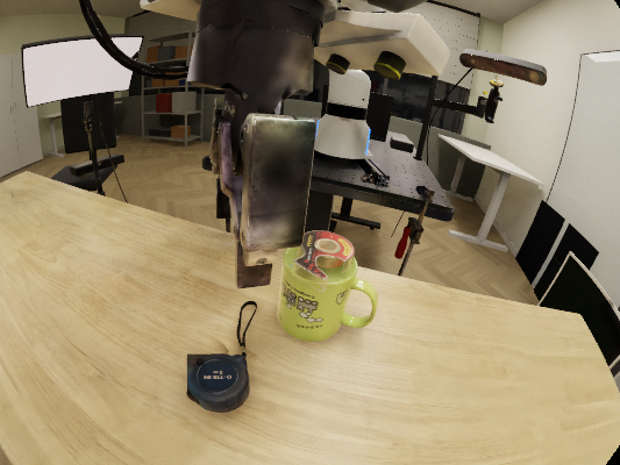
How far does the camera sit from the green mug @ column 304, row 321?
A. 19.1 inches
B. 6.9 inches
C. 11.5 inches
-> C. 11.5 inches
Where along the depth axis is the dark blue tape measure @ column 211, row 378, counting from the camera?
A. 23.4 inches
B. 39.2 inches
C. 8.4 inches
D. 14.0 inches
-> C. 8.4 inches
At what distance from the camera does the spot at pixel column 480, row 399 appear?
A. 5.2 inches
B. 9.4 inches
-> B. 9.4 inches
